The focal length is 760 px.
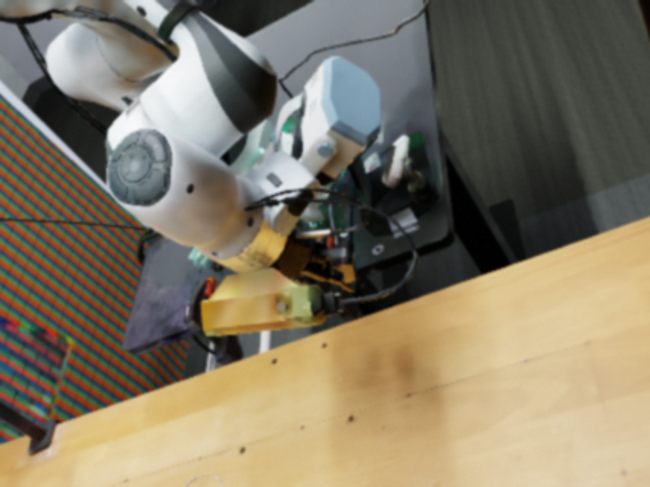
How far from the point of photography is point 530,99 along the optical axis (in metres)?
2.500

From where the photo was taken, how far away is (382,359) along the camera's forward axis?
3.145 ft

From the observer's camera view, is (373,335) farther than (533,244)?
No

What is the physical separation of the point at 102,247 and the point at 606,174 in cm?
142.0

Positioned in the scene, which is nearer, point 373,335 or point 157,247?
point 373,335

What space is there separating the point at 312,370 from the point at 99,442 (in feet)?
1.220

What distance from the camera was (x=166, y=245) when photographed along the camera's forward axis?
143.1 cm

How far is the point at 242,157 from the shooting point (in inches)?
47.12

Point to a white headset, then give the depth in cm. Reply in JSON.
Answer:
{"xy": [337, 110], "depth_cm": 101.5}

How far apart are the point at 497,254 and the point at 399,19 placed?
0.556 meters

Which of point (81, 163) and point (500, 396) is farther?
point (81, 163)

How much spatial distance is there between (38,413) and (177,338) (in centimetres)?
65.2

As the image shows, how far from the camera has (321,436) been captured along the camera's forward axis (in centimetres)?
93.2

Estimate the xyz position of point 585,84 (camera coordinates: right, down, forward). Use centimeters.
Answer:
(82.2, -50.2, 241.0)

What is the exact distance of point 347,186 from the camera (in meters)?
1.233

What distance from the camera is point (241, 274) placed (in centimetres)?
77.7

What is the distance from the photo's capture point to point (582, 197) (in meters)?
2.121

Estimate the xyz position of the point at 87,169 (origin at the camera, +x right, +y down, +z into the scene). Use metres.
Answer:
(-0.685, -0.213, 2.194)
